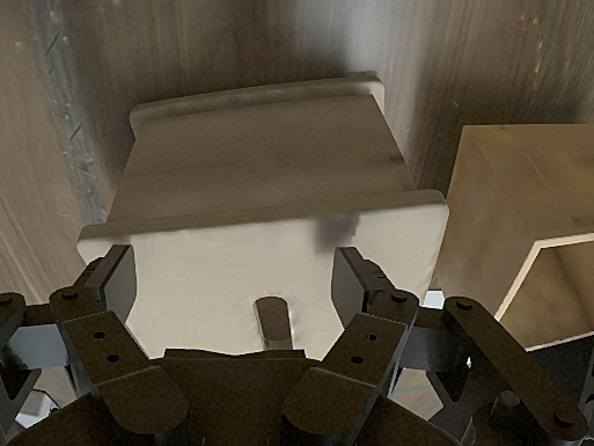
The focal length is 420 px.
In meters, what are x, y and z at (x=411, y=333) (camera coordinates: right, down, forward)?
(0.032, 0.030, 0.109)

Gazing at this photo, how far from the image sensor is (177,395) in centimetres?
6.1

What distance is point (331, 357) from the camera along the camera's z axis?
7.8 cm

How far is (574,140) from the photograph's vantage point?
213 mm

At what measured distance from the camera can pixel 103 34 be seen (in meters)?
0.20

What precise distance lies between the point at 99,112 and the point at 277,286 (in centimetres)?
15.5

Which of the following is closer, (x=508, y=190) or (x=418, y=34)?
(x=508, y=190)

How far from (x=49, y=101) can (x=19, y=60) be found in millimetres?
33

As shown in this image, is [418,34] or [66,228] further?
[66,228]

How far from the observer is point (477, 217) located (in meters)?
0.22

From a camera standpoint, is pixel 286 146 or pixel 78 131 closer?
pixel 286 146

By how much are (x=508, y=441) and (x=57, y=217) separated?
0.32 metres

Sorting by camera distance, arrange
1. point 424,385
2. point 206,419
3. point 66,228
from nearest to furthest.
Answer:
point 206,419
point 66,228
point 424,385

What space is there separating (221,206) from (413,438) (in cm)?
12.6

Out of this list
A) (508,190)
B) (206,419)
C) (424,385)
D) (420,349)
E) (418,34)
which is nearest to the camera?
(206,419)

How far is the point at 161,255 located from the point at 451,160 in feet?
0.69

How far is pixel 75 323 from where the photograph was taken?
0.08 meters

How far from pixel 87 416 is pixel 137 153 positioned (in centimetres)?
16.6

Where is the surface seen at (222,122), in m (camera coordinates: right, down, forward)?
(-0.039, -0.054, 0.219)

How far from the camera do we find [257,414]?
0.07m

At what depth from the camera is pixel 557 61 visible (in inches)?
8.98

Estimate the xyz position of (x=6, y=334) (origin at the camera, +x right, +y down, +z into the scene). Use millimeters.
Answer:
(-69, 28, 82)

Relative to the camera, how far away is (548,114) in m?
0.26
